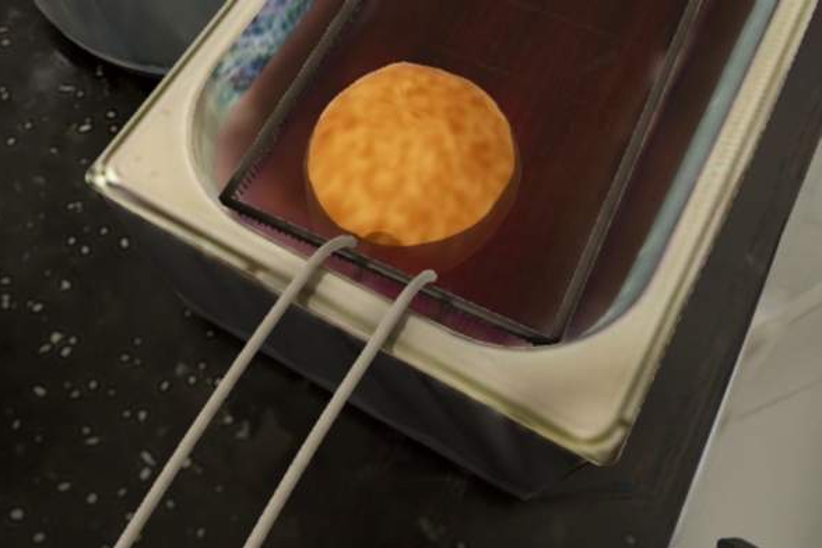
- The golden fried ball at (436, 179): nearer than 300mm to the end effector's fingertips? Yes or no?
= yes
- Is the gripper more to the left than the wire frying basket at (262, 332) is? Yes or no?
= no
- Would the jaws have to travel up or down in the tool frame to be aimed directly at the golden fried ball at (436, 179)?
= up
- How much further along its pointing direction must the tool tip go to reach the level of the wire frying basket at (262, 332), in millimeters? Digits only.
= 96
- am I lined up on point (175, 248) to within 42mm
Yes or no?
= no
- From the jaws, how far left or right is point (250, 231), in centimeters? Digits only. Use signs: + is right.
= -4.0
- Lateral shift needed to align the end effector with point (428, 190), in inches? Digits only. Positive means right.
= +0.6
